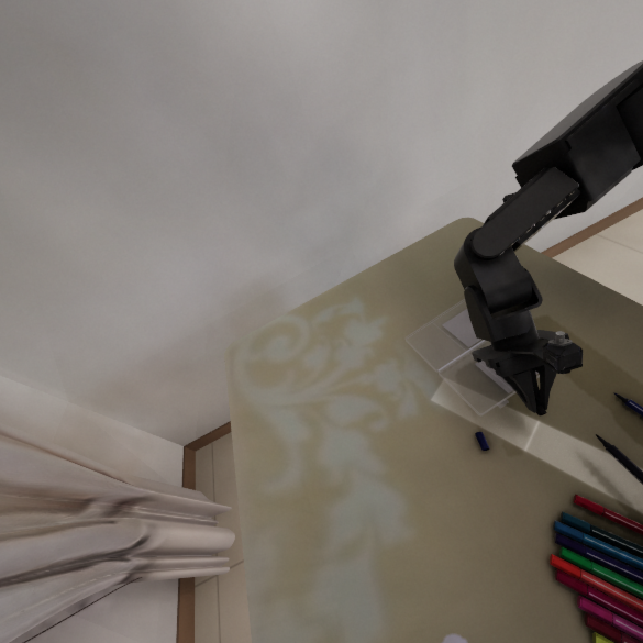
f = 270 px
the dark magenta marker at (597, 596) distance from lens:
270mm.
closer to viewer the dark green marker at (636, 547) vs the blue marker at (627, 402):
The dark green marker.
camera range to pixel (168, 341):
1033mm.
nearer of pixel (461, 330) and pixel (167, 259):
Pixel (461, 330).
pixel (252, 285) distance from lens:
997mm.
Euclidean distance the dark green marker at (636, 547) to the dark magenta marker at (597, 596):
72mm.
